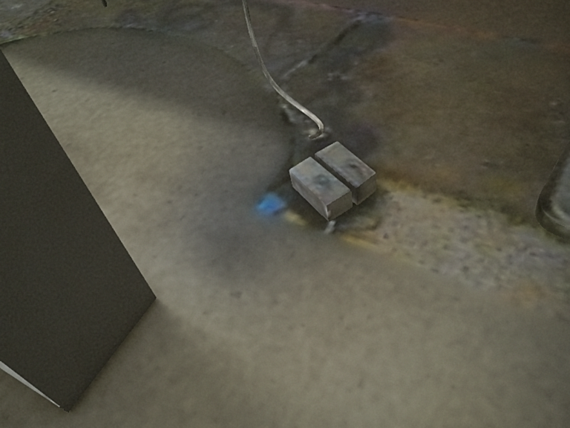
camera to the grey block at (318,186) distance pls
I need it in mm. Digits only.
611
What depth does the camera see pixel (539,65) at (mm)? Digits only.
742
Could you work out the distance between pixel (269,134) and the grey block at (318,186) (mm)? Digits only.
153
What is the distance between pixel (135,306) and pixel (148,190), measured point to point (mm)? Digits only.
190
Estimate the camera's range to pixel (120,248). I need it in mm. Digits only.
500
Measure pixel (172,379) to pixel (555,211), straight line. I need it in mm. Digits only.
428
